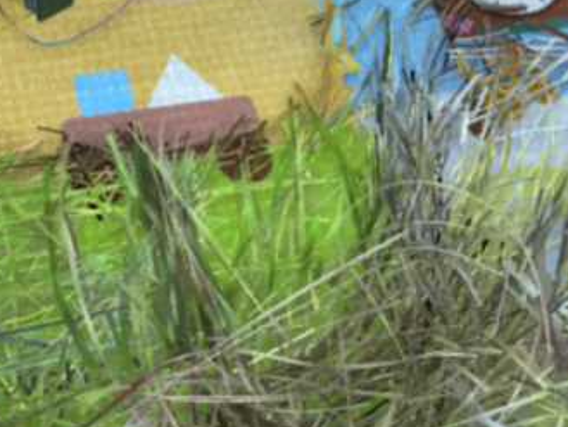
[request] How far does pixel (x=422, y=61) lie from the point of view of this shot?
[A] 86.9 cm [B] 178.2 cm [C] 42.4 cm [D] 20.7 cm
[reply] [A] 86.9 cm
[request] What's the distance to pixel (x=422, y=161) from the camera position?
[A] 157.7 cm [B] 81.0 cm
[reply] [B] 81.0 cm
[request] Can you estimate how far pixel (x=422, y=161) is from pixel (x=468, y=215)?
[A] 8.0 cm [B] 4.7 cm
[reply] [B] 4.7 cm
